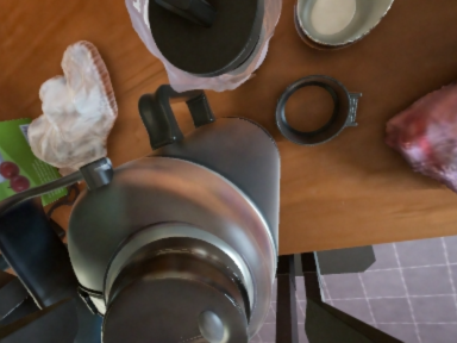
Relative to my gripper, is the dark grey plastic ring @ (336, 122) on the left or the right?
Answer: right
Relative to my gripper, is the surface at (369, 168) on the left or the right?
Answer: right
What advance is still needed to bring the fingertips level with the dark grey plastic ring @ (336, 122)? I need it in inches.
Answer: 7.6 inches
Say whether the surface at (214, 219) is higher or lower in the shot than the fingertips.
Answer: higher
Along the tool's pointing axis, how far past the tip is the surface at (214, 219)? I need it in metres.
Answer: 0.022 metres
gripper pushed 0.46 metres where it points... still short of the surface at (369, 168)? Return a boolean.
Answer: false
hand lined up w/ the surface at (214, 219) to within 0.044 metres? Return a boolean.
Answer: true
